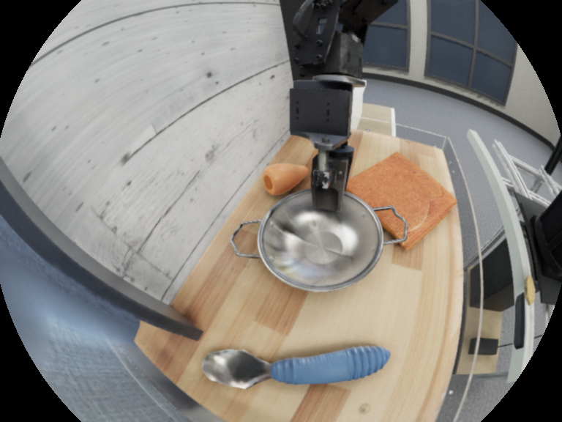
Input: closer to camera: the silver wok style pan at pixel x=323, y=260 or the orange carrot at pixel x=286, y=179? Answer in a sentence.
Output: Of the silver wok style pan at pixel x=323, y=260 and the orange carrot at pixel x=286, y=179, the camera is closer to the silver wok style pan.
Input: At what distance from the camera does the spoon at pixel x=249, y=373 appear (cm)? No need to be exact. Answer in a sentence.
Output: Seen from the camera, the spoon at pixel x=249, y=373 lies at a depth of 11 centimetres.
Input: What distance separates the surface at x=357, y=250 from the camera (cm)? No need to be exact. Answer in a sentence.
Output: From where the picture was taken, the surface at x=357, y=250 is about 16 centimetres away.
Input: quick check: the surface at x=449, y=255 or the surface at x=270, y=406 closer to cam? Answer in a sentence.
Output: Of the two, the surface at x=449, y=255 and the surface at x=270, y=406, the one nearest the camera is the surface at x=270, y=406.
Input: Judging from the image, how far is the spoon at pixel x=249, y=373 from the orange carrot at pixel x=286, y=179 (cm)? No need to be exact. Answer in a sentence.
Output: As the crow flies, the spoon at pixel x=249, y=373 to the orange carrot at pixel x=286, y=179 is 18 centimetres.
